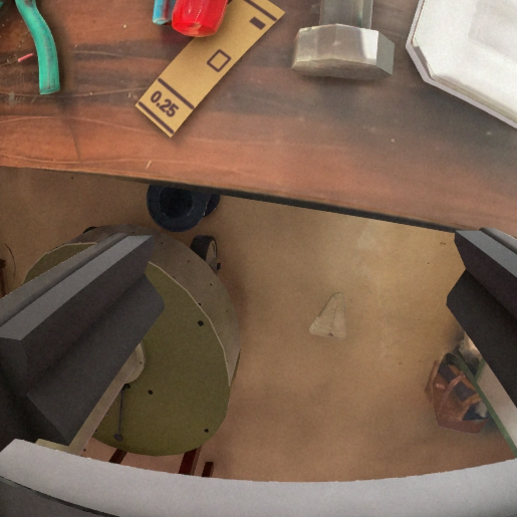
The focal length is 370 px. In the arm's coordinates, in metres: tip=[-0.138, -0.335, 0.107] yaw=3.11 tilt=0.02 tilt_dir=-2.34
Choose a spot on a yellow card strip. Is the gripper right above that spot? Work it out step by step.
Yellow card strip: pixel (246, 17)
Going straight down, the gripper lands at: (303, 194)
Gap right in the picture ≈ -0.031 m
Gap up in the picture ≈ 0.109 m
Picture right, in the arm's axes = (cos(yaw), sin(yaw)) = (cos(3.11), sin(3.11)) = (-1.000, 0.032)
Picture up, in the arm's axes = (-sin(yaw), cos(yaw)) = (-0.032, -1.000)
Move = gap right × picture right + gap up × picture up = -0.031 × (-1.000, 0.032) + 0.109 × (-0.032, -1.000) = (0.028, -0.110) m
New position = tip + move = (-0.138, -0.335) + (0.028, -0.110) = (-0.110, -0.445) m
Length of the move = √(0.028² + (-0.110)²) = 0.114 m
Lined up (within 0.02 m)? 0.114 ≥ 0.02, so no
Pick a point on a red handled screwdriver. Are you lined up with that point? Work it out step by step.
Red handled screwdriver: pixel (208, 7)
Going straight down, the gripper lands at: (303, 194)
Gap right in the picture ≈ -0.047 m
Gap up in the picture ≈ 0.109 m
Picture right, in the arm's axes = (cos(yaw), sin(yaw)) = (cos(3.11), sin(3.11)) = (-1.000, 0.032)
Picture up, in the arm's axes = (-sin(yaw), cos(yaw)) = (-0.032, -1.000)
Move = gap right × picture right + gap up × picture up = -0.047 × (-1.000, 0.032) + 0.109 × (-0.032, -1.000) = (0.044, -0.111) m
New position = tip + move = (-0.138, -0.335) + (0.044, -0.111) = (-0.094, -0.446) m
Length of the move = √(0.044² + (-0.111)²) = 0.119 m
Lined up (within 0.02 m)? 0.119 ≥ 0.02, so no
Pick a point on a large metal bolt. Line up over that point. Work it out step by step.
Large metal bolt: pixel (316, 47)
Going straight down, the gripper lands at: (303, 194)
Gap right in the picture ≈ 0.008 m
Gap up in the picture ≈ 0.077 m
Picture right, in the arm's axes = (cos(yaw), sin(yaw)) = (cos(3.11), sin(3.11)) = (-1.000, 0.032)
Picture up, in the arm's axes = (-sin(yaw), cos(yaw)) = (-0.032, -1.000)
Move = gap right × picture right + gap up × picture up = 0.008 × (-1.000, 0.032) + 0.077 × (-0.032, -1.000) = (-0.010, -0.077) m
New position = tip + move = (-0.138, -0.335) + (-0.010, -0.077) = (-0.148, -0.412) m
Length of the move = √((-0.010)² + (-0.077)²) = 0.078 m
Lined up to begin with (within 0.02 m)? 0.078 ≥ 0.02, so no
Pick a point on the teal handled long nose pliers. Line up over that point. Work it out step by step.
Teal handled long nose pliers: pixel (28, 4)
Going straight down, the gripper lands at: (303, 194)
Gap right in the picture ≈ -0.184 m
Gap up in the picture ≈ 0.151 m
Picture right, in the arm's axes = (cos(yaw), sin(yaw)) = (cos(3.11), sin(3.11)) = (-1.000, 0.032)
Picture up, in the arm's axes = (-sin(yaw), cos(yaw)) = (-0.032, -1.000)
Move = gap right × picture right + gap up × picture up = -0.184 × (-1.000, 0.032) + 0.151 × (-0.032, -1.000) = (0.179, -0.157) m
New position = tip + move = (-0.138, -0.335) + (0.179, -0.157) = (0.041, -0.492) m
Length of the move = √(0.179² + (-0.157)²) = 0.238 m
Lined up to begin with (within 0.02 m)? 0.238 ≥ 0.02, so no
